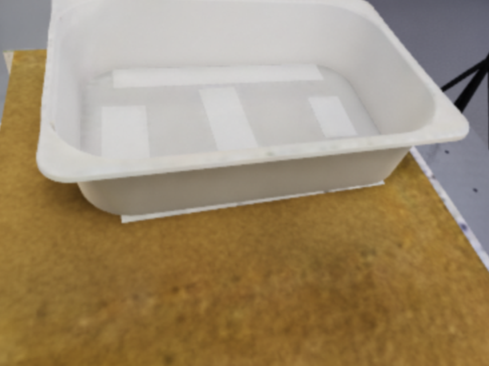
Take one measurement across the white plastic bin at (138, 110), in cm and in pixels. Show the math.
True size ≈ 42.0 cm
Edge pixels: (41, 102), (464, 116)
Size in pixels = √((464 − 41)² + (116 − 102)²) = 423 px
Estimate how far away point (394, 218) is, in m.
0.504
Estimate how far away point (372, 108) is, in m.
0.617
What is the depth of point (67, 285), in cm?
38.3
